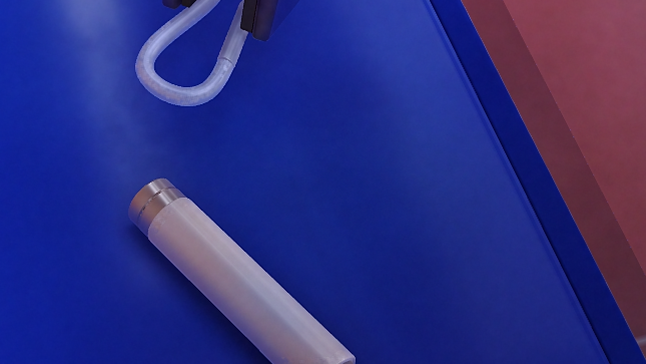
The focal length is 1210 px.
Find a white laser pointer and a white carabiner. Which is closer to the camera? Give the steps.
White laser pointer: pixel (297, 341), depth ~ 24.8 cm
White carabiner: pixel (230, 44), depth ~ 27.8 cm
Compare the depths: 24.8 < 27.8
Closer to the camera: white laser pointer
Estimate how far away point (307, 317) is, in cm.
25.2
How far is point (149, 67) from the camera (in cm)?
27.4
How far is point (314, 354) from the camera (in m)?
0.247
